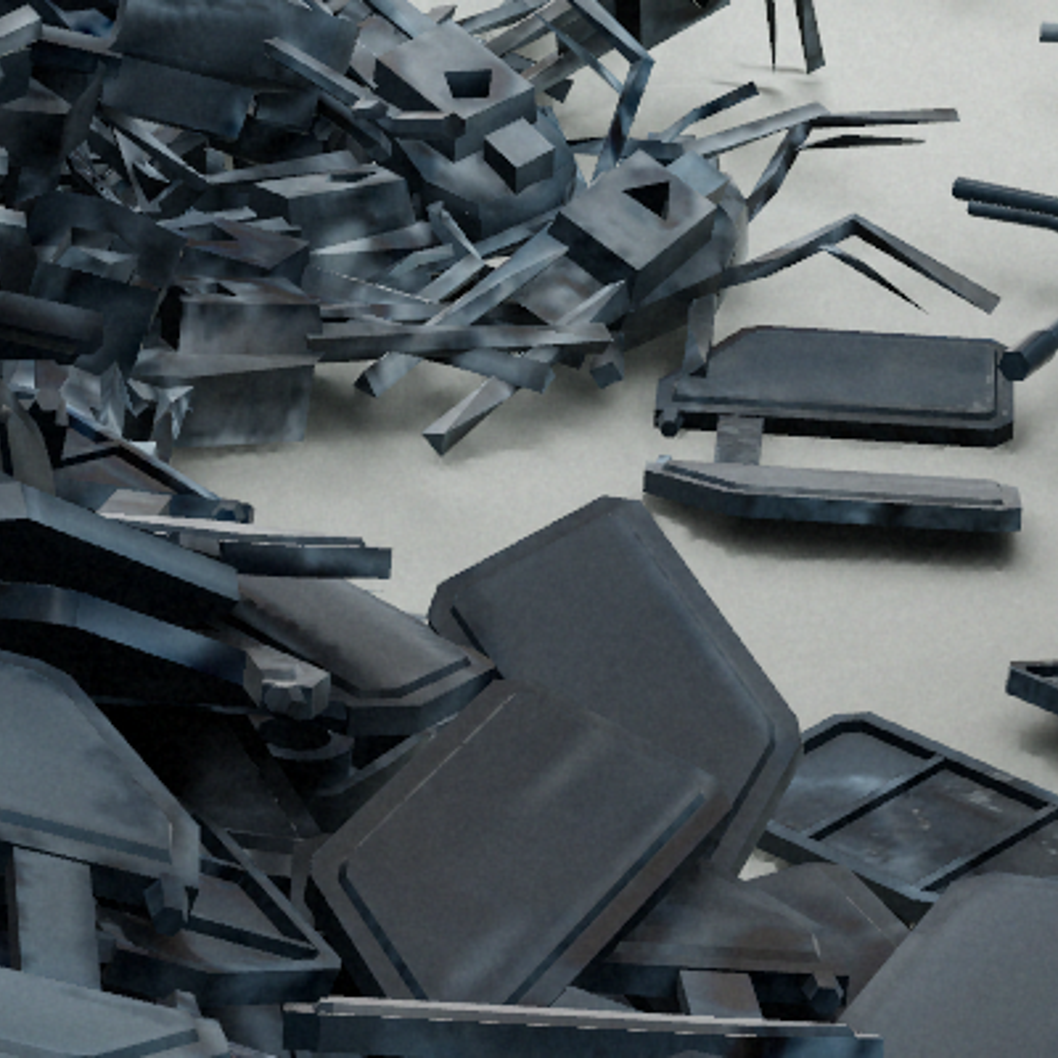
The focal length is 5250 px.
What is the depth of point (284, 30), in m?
0.608
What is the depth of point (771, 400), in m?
0.636
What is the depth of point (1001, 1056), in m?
0.389
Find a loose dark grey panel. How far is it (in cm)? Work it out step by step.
Pixel: (755, 387)
Edges: (653, 414), (1012, 436)
Apparent size = √((1012 − 653)² + (436 − 414)²) = 360 px
True size ≈ 4.4 cm
Depth = focal length × true size ÷ apparent size = 5250 × 4.4 ÷ 360 = 64.2 cm
